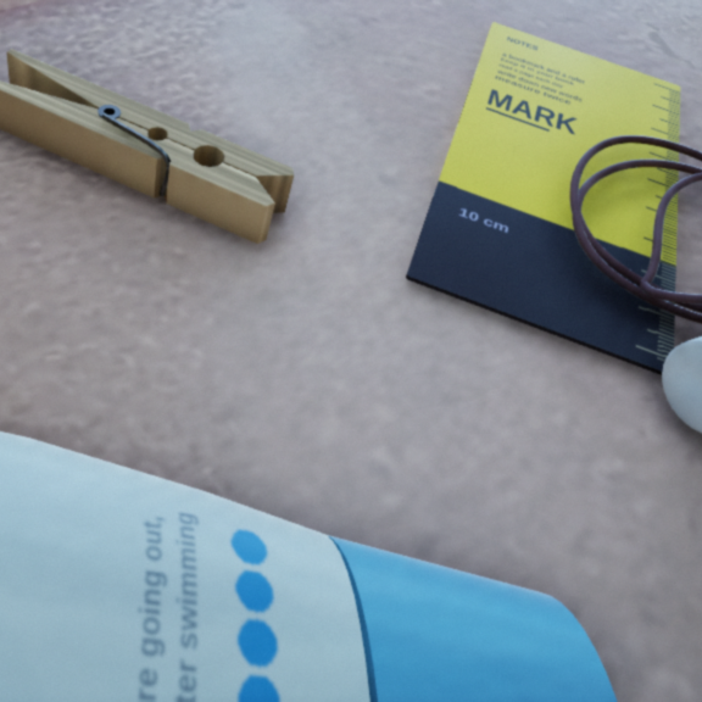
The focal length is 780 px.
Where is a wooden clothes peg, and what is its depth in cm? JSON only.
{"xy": [123, 133], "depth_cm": 14.0}
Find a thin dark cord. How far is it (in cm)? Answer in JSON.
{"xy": [590, 245], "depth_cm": 14.8}
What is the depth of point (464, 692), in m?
0.073
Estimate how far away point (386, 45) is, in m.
0.189
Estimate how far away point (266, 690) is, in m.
0.066
